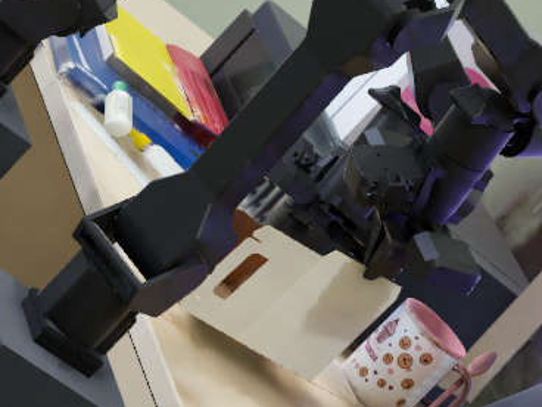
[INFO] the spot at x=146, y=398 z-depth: 11 feet.
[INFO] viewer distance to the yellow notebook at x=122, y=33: 9 feet.
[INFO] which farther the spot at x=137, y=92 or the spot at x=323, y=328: The spot at x=137, y=92.
